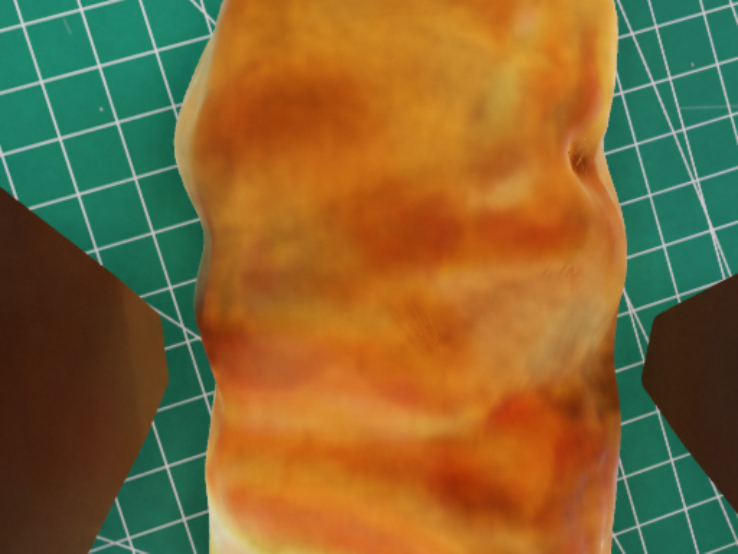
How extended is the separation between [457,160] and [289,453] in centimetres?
3.9

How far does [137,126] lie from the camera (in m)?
0.115

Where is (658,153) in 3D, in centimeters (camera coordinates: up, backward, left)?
(2.3, -13.0, -5.5)

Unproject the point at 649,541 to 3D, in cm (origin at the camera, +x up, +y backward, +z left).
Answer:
(-5.1, -13.4, -5.4)

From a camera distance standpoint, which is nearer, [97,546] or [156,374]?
[156,374]

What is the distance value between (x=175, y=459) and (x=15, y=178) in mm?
56

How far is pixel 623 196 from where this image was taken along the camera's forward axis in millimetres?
129

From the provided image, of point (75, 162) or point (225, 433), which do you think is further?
point (75, 162)

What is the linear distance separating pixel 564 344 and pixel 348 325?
0.025 m

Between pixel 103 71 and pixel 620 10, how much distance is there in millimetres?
95

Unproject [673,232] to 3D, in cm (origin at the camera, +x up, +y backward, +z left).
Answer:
(0.8, -13.1, -5.8)

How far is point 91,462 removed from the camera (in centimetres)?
7.2

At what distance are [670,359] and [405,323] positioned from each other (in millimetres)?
41

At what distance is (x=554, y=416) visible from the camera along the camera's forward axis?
3.24 inches

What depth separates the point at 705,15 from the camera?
12.9 centimetres

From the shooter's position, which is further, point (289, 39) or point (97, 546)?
point (97, 546)

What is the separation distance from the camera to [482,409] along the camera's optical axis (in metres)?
0.077

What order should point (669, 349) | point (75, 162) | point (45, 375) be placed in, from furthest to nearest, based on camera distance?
point (75, 162) > point (669, 349) > point (45, 375)

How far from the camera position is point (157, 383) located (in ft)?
0.311

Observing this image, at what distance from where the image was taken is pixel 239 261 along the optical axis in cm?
7.6

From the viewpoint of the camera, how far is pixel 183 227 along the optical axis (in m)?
0.118

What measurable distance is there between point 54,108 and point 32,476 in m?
0.075

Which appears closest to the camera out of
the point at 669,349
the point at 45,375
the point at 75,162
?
the point at 45,375
